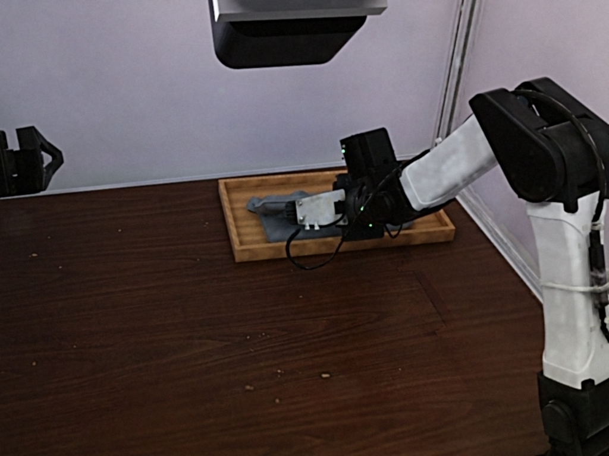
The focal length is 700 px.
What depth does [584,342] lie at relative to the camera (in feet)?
2.255

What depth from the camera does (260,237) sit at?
1.154m

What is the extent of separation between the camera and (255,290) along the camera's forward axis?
105.9 cm

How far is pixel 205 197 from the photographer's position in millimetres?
1259

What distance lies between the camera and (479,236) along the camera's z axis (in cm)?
120.3

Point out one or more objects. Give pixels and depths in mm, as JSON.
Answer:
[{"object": "wooden tray", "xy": [247, 182], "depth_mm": 1270}]

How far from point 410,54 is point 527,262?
0.443 m

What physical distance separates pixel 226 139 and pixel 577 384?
81.7 centimetres

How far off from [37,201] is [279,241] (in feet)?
1.439

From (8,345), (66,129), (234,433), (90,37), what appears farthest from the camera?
(66,129)

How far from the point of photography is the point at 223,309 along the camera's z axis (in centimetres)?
102.1

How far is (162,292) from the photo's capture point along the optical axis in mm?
1044

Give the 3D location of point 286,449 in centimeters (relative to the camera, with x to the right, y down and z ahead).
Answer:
(-2.1, 26.2, 82.8)

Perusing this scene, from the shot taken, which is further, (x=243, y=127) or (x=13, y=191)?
(x=243, y=127)

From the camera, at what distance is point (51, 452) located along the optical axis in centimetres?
80.9

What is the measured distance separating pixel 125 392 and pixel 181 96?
22.46 inches

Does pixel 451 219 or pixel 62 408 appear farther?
pixel 451 219

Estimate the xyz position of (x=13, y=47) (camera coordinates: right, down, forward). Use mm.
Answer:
(-465, -289, 1123)
